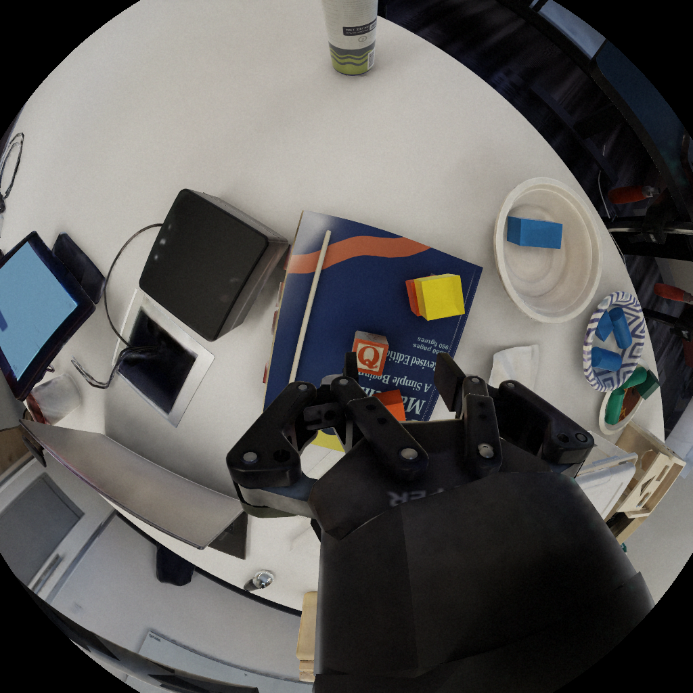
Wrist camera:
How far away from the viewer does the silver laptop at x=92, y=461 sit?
24.3 centimetres
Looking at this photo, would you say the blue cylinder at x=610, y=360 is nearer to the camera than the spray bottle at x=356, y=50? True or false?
false
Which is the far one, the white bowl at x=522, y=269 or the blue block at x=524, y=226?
the white bowl
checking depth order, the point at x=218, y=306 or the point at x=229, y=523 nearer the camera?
the point at x=218, y=306
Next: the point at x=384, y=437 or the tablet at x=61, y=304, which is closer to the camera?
the point at x=384, y=437
